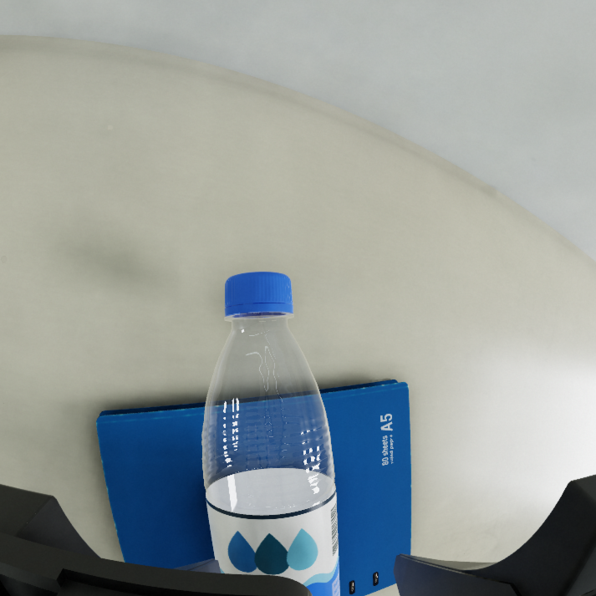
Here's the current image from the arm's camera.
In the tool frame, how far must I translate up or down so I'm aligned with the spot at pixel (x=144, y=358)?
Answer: The up/down move of the end effector in its own frame that lines it up with the spot at pixel (x=144, y=358) is 6.9 cm up.
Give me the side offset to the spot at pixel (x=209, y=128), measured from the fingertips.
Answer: The TCP must translate sideways to align with the spot at pixel (x=209, y=128), by 5.5 cm left.
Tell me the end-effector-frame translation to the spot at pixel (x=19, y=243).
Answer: Using the gripper's own axes, the move from the fingertips to the spot at pixel (x=19, y=243) is 15.5 cm left, 13.7 cm up and 6.6 cm forward.
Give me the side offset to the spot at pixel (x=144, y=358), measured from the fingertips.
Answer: The TCP must translate sideways to align with the spot at pixel (x=144, y=358), by 8.5 cm left.
